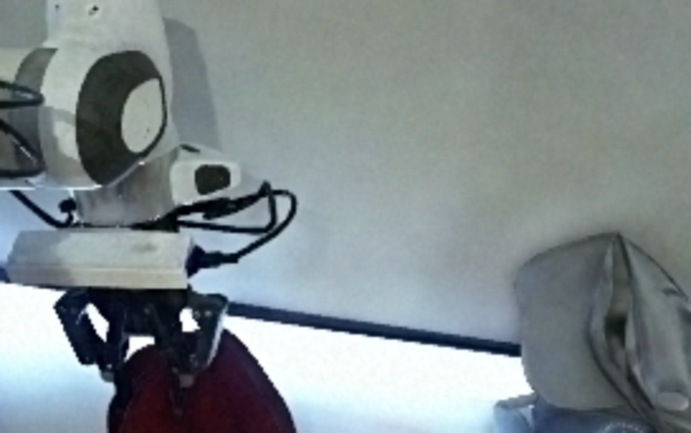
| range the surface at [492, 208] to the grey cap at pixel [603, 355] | 0.18m. |
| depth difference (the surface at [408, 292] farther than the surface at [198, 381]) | 0.24m. |
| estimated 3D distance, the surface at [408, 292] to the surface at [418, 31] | 0.30m. |
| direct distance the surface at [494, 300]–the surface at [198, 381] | 0.37m. |
